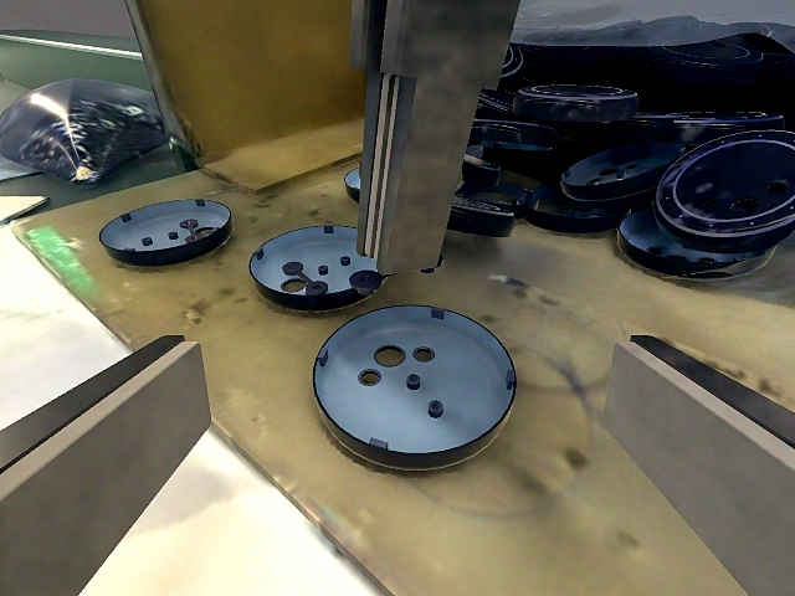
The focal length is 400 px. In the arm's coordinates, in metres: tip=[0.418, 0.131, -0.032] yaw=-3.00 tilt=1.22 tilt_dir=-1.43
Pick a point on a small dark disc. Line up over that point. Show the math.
Small dark disc: pixel (365, 279)
Where the gripper would land: (405, 510)
Gap right in the picture ≈ -0.011 m
Gap up in the picture ≈ 0.048 m
Picture right, in the arm's axes = (cos(yaw), sin(yaw)) = (cos(-3.00), sin(-3.00)) = (-0.990, -0.141)
Picture up, in the arm's axes = (-sin(yaw), cos(yaw)) = (0.141, -0.990)
Move = gap right · picture right + gap up · picture up = -0.011 · (-0.990, -0.141) + 0.048 · (0.141, -0.990) = (0.018, -0.046) m
New position = tip + move = (0.418, 0.131) + (0.018, -0.046) = (0.436, 0.085) m
Length of the move = √(0.018² + (-0.046)²) = 0.049 m
Already lined up (within 0.02 m)? 0.049 ≥ 0.02, so no
